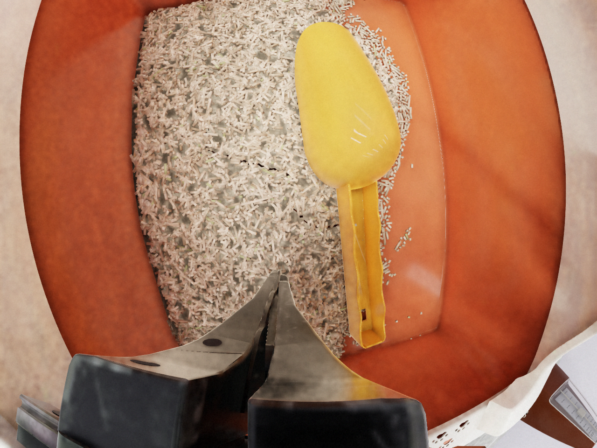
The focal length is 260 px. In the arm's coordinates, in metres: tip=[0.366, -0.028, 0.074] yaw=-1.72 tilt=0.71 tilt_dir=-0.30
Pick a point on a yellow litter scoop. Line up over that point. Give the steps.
Yellow litter scoop: pixel (330, 115)
Going straight down, the gripper lands at: (274, 252)
Gap right in the picture ≈ 0.027 m
Gap up in the picture ≈ 0.080 m
Picture right, in the arm's axes = (cos(yaw), sin(yaw)) = (cos(-1.72), sin(-1.72)) = (-0.149, -0.989)
Picture up, in the arm's axes = (-sin(yaw), cos(yaw)) = (0.989, -0.149)
Move = gap right * picture right + gap up * picture up = 0.027 * (-0.149, -0.989) + 0.080 * (0.989, -0.149) = (0.075, -0.039) m
Target = tip + move = (0.366, -0.028) + (0.075, -0.039) = (0.441, -0.067) m
Distance to move = sqrt(0.075^2 + (-0.039)^2) = 0.085 m
Lined up to begin with (within 0.02 m)? 0.085 >= 0.02, so no
